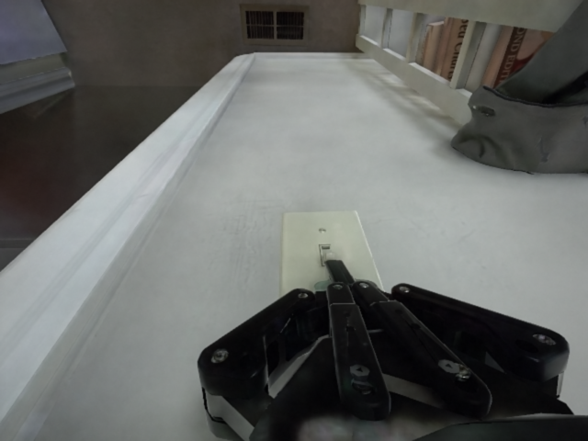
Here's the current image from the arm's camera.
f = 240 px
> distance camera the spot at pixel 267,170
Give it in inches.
12.8 in
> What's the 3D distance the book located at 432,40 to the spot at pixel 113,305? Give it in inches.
30.0 in
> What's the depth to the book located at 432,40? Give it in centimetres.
56.3 cm
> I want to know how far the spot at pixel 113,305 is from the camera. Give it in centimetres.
17.6 cm
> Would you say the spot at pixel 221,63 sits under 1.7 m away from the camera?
yes
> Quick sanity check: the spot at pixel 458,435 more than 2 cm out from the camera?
yes
